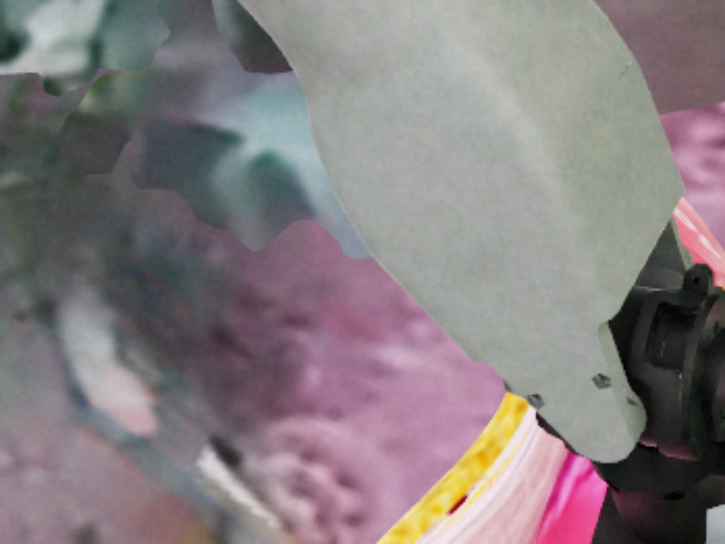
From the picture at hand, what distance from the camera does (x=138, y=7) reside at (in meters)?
1.147

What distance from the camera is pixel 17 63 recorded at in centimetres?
115.9

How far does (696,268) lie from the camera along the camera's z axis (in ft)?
2.938

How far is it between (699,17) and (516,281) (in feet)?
1.559

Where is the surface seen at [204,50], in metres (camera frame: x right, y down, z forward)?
(-0.079, -0.110, 1.192)

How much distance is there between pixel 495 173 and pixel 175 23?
0.393 metres

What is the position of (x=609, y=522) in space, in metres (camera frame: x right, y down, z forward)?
(0.105, 0.106, 1.023)

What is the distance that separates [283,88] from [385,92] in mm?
352

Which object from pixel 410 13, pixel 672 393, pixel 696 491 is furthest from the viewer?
pixel 696 491

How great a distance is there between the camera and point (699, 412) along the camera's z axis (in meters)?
0.899

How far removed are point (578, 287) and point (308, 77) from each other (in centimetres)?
12.2

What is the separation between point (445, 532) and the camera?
3.278 feet

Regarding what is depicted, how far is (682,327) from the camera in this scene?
893mm

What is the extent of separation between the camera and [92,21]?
1150 millimetres

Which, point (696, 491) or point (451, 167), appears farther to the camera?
point (696, 491)

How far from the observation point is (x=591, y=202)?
847mm

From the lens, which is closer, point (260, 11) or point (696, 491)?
point (260, 11)

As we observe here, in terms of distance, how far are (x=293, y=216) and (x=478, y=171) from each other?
0.348 metres

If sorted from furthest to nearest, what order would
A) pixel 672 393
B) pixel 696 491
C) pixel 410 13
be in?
pixel 696 491
pixel 672 393
pixel 410 13

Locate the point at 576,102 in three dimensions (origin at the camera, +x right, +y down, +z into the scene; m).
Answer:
(0.076, -0.060, 0.853)

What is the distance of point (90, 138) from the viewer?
1193 mm

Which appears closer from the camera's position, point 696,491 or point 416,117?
point 416,117

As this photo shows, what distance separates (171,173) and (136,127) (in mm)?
30
